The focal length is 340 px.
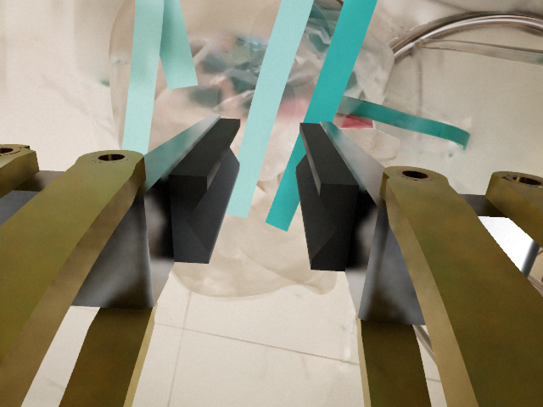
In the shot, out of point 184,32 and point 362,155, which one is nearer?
point 362,155

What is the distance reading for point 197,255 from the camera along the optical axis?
2.90 inches

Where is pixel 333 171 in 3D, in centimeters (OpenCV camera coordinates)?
(1.3, -0.7, 7.4)

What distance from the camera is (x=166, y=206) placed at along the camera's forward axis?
2.63 inches

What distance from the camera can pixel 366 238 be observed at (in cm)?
6.0

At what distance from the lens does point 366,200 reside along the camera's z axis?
0.061 metres

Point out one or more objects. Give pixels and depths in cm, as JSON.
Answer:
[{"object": "metal stool", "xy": [426, 34], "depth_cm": 42.9}, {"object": "light blue strip", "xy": [253, 141], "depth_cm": 19.3}, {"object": "teal strip", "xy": [352, 37], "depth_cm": 17.4}]

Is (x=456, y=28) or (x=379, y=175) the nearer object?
(x=379, y=175)

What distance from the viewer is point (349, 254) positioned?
72mm

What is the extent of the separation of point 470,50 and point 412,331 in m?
0.349

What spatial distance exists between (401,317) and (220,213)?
0.050m

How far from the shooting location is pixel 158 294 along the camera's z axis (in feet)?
0.211

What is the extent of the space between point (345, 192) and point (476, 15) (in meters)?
0.485

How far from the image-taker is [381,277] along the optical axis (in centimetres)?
5.8

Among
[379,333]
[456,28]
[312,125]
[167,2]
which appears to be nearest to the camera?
[379,333]

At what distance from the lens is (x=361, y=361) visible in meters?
0.058

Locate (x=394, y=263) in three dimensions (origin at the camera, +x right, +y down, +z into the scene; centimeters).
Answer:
(2.0, 1.0, 5.7)

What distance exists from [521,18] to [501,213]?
20.03 inches
